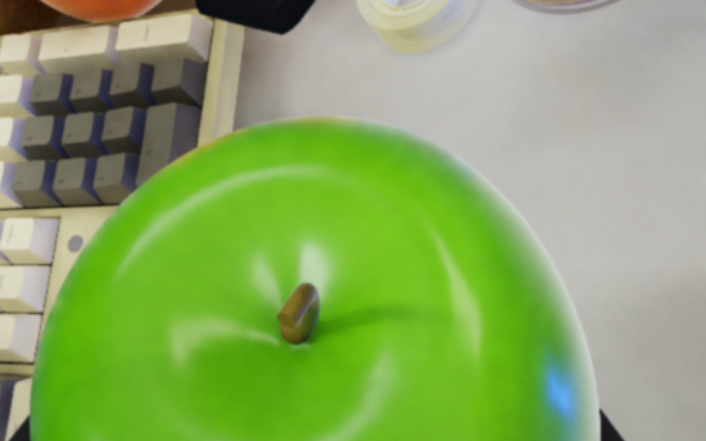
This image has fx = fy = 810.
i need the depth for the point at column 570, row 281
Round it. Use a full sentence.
Looking through the camera, the point at column 570, row 281 is about 10 in away.
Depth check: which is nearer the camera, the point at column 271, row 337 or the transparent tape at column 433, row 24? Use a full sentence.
In the comparison between the point at column 271, row 337 and the transparent tape at column 433, row 24, the closer to the camera is the point at column 271, row 337.
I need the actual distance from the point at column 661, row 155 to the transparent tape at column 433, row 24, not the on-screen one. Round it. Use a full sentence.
The distance of the point at column 661, row 155 from the transparent tape at column 433, row 24 is about 4 in.
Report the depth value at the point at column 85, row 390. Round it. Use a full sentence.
The distance between the lens and the point at column 85, row 390 is 4 in.
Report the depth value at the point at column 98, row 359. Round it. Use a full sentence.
In this image, the depth of the point at column 98, row 359 is roughly 4 in.
